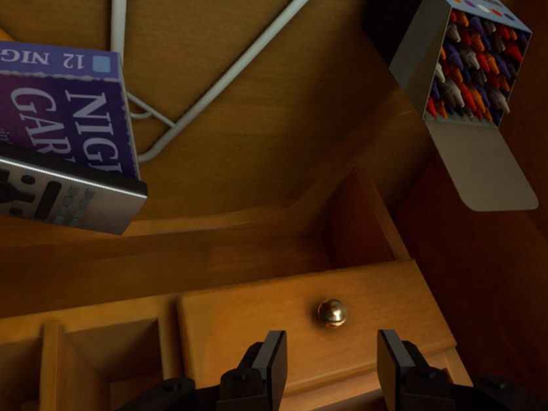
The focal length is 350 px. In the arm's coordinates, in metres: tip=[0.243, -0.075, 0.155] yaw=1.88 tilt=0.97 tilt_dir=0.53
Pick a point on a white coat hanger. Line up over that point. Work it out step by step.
White coat hanger: at (197, 109)
Going straight down, the gripper lands at: (228, 36)
Gap right in the picture ≈ -0.039 m
Gap up in the picture ≈ -0.046 m
Picture right, in the arm's axes = (cos(yaw), sin(yaw)) = (cos(1.88), sin(1.88)) = (-0.304, 0.953)
Picture up, in the arm's axes = (-sin(yaw), cos(yaw)) = (-0.953, -0.304)
Move = gap right · picture right + gap up · picture up = -0.039 · (-0.304, 0.953) + (-0.046) · (-0.953, -0.304) = (0.056, -0.023) m
Goal = tip + move = (0.243, -0.075) + (0.056, -0.023) = (0.299, -0.098) m
Distance to move = √(0.056² + (-0.023)²) = 0.061 m
Lined up to begin with (within 0.02 m)? 0.061 ≥ 0.02, so no
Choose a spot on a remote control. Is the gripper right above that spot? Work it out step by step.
Remote control: at (16, 168)
Going straight down, the gripper lands at: (228, 36)
Gap right in the picture ≈ -0.133 m
Gap up in the picture ≈ 0.004 m
Picture right, in the arm's axes = (cos(yaw), sin(yaw)) = (cos(1.88), sin(1.88)) = (-0.304, 0.953)
Picture up, in the arm's axes = (-sin(yaw), cos(yaw)) = (-0.953, -0.304)
Move = gap right · picture right + gap up · picture up = -0.133 · (-0.304, 0.953) + 0.004 · (-0.953, -0.304) = (0.037, -0.128) m
Goal = tip + move = (0.243, -0.075) + (0.037, -0.128) = (0.280, -0.203) m
Distance to move = √(0.037² + (-0.128)²) = 0.133 m
Lined up (within 0.02 m)? 0.133 ≥ 0.02, so no
